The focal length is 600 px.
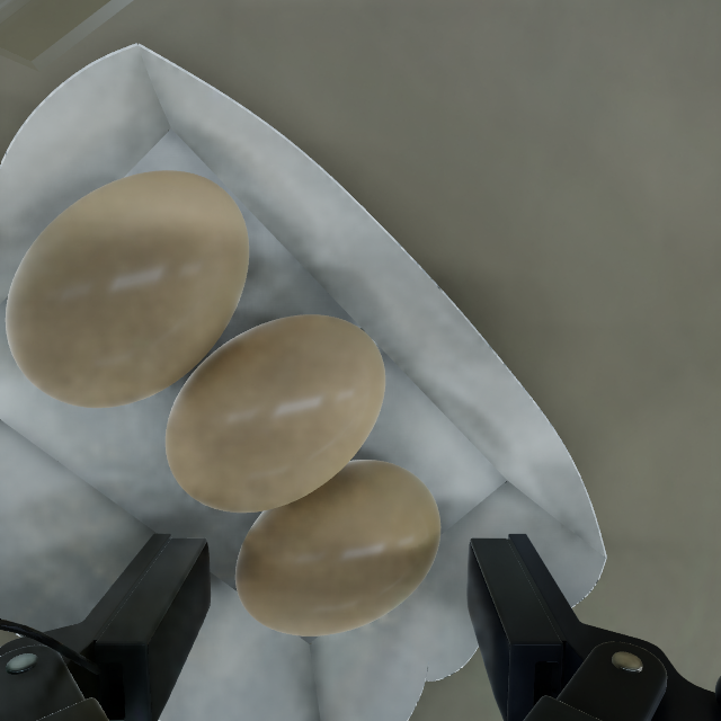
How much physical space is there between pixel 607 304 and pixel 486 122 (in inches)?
2.55

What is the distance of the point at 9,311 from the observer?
0.119m

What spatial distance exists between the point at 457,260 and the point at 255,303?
0.057m

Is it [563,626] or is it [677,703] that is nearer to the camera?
[677,703]

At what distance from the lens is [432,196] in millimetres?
158

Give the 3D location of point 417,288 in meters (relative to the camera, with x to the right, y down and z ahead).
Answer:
(0.013, -0.016, 0.132)

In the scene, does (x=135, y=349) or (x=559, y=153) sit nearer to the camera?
(x=135, y=349)

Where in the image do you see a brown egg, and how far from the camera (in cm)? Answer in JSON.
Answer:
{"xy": [295, 571], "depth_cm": 14.5}

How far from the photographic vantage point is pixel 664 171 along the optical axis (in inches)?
6.48

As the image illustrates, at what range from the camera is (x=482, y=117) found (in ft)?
0.502

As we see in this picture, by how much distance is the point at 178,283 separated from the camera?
0.382 feet

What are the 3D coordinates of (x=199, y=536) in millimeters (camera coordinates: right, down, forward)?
(-49, 54, 183)

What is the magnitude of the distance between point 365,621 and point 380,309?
0.079 m

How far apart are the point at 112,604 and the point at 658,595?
192 mm

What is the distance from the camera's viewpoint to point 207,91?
0.356 ft

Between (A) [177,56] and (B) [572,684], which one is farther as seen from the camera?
(A) [177,56]

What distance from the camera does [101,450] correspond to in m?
0.169

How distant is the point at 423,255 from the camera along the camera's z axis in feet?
0.536
